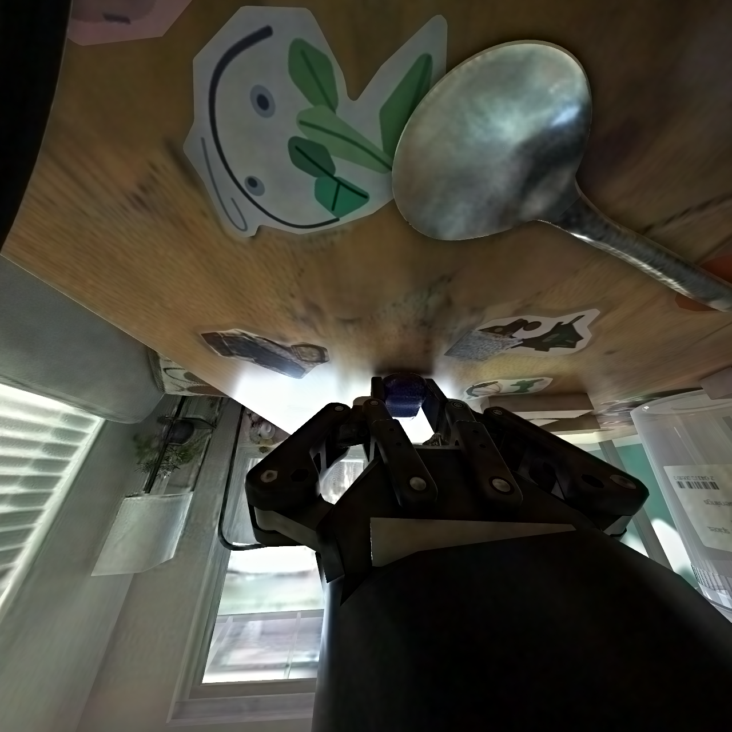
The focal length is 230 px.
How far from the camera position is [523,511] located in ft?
0.227

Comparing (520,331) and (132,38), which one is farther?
(520,331)

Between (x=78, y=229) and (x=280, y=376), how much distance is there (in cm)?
11.2

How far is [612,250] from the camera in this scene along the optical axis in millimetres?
65

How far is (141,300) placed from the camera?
10.1cm

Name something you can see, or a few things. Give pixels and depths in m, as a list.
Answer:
- metal spoon [505, 135]: 0.050 m

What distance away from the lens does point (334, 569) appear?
0.181 ft

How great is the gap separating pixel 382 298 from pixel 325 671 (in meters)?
0.101

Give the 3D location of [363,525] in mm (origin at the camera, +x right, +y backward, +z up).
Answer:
(-1, -63, -44)

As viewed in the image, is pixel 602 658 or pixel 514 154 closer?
pixel 602 658

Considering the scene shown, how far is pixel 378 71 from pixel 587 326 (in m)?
0.132

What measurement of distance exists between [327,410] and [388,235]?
0.262ft

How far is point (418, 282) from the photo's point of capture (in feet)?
0.296

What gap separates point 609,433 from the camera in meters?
0.326

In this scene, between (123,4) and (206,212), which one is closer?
(123,4)

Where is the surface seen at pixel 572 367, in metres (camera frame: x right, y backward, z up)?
(0.135, -0.151, -0.001)

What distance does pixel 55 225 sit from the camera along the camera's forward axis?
2.83 inches

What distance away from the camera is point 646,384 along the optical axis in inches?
6.84
